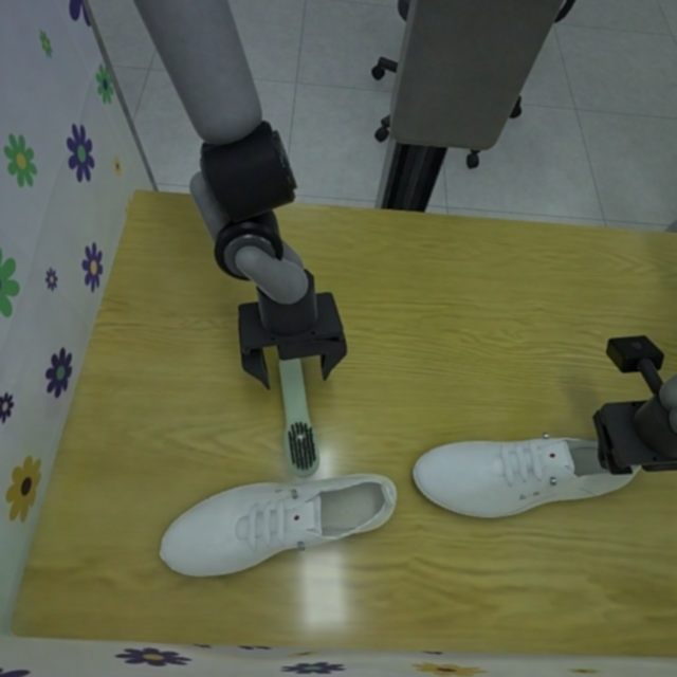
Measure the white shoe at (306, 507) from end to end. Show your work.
Real span: about 25.9 cm
Edges: (159, 553), (391, 481)
Span in the image = sqrt((391 - 159)^2 + (553 - 481)^2) = 243 px
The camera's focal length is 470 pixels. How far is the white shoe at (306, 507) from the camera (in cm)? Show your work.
Distance = focal length * real span / span in the image = 470 * 25.9 / 243 = 50.1 cm
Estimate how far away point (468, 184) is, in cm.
180.5
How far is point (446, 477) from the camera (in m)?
0.552
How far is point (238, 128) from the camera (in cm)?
34.0
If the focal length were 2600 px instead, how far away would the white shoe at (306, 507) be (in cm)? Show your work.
Distance = focal length * real span / span in the image = 2600 * 25.9 / 243 = 277.1 cm
